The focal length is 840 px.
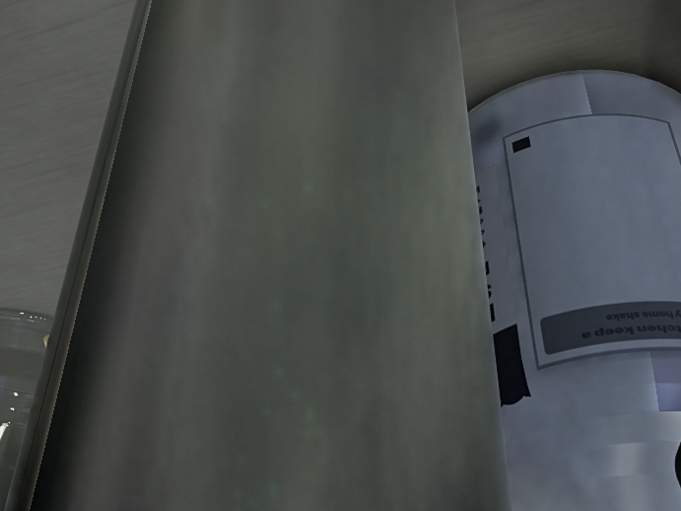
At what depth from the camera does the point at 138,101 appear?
0.338 feet

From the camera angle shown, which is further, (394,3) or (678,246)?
(678,246)

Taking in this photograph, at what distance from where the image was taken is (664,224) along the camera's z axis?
230 mm

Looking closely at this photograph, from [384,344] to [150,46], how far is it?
0.181 feet

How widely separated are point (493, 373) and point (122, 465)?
4.2 cm

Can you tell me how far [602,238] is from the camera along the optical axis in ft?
0.748

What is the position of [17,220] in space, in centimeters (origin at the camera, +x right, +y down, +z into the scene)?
(-13.2, -1.4, 34.3)

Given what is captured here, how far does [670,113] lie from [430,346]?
8.30 inches

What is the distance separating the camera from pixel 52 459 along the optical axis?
7.6 centimetres

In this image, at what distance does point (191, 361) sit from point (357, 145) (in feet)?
0.104

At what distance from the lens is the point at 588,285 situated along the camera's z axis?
0.724ft

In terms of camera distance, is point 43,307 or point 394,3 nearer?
point 394,3

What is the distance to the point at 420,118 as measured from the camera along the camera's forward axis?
102 millimetres

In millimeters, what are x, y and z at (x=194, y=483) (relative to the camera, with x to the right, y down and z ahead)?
(-12, 18, 68)

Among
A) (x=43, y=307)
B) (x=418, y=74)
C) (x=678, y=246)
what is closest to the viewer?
(x=418, y=74)

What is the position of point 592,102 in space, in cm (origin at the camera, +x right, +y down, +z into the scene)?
(7.8, -4.8, 26.0)

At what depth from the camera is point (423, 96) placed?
4.13 inches

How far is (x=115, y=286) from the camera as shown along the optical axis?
8.4cm

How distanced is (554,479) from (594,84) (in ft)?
0.412

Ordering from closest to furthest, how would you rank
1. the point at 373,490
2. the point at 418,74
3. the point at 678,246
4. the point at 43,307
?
the point at 373,490 < the point at 418,74 < the point at 678,246 < the point at 43,307

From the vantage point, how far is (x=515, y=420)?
21.7 centimetres

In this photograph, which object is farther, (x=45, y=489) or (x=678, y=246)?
(x=678, y=246)
